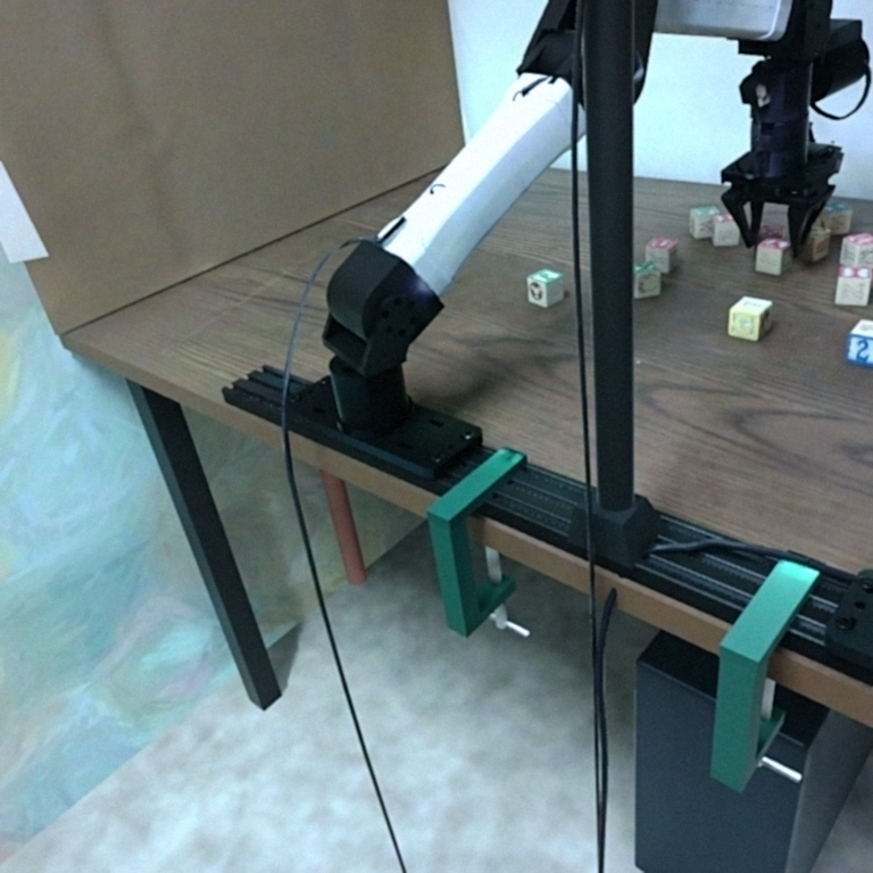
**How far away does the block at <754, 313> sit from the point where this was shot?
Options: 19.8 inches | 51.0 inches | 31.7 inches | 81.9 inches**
31.7 inches

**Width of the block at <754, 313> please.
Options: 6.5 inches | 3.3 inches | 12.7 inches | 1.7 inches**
1.7 inches

